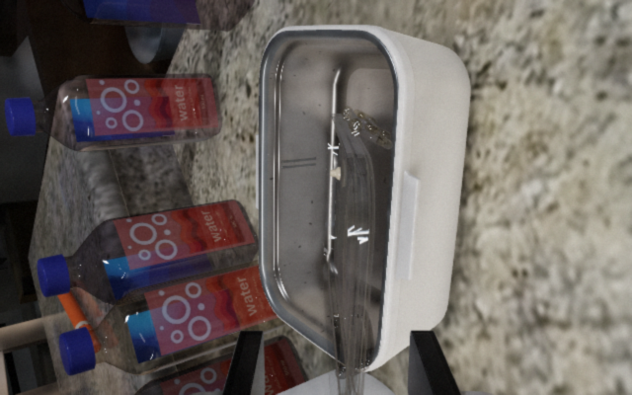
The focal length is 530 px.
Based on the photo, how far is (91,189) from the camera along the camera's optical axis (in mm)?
512

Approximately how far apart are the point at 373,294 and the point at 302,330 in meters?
0.055

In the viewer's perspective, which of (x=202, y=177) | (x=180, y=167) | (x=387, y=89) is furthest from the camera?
(x=180, y=167)

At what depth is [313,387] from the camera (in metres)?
0.372

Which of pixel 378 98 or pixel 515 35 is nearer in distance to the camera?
pixel 515 35

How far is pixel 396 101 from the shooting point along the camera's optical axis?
0.241 metres

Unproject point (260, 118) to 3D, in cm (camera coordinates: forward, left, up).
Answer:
(33.6, 3.5, 5.0)

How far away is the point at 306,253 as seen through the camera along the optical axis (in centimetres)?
37.5

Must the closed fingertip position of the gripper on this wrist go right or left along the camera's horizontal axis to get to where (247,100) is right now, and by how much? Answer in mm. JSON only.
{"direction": "left", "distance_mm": 67}

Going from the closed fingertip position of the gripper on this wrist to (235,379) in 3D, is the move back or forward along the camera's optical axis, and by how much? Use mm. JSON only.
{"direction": "back", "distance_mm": 31}

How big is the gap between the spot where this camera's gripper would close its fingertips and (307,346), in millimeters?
283

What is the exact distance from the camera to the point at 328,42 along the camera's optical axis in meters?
0.289

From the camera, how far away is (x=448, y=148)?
0.898 feet

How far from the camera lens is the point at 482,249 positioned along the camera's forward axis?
29.0cm

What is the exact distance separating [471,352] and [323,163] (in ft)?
0.498

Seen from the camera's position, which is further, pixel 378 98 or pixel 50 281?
pixel 50 281

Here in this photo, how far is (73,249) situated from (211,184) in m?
0.188

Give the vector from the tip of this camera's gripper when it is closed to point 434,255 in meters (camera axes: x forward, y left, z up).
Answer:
(0.115, -0.056, 0.020)

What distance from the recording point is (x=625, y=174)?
0.742 feet

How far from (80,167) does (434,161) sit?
0.387 m

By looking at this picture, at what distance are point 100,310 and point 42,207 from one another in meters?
0.249

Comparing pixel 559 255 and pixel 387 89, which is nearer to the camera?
pixel 559 255

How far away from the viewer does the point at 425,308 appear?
0.292 m

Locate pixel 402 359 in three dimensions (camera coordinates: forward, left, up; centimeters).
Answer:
(35.4, -5.7, -10.8)

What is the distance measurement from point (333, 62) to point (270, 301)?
0.533 ft

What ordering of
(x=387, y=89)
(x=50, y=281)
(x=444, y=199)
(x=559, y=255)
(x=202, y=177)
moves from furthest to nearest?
(x=202, y=177) → (x=50, y=281) → (x=387, y=89) → (x=444, y=199) → (x=559, y=255)

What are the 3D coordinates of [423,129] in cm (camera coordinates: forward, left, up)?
(25.3, -5.1, 3.2)
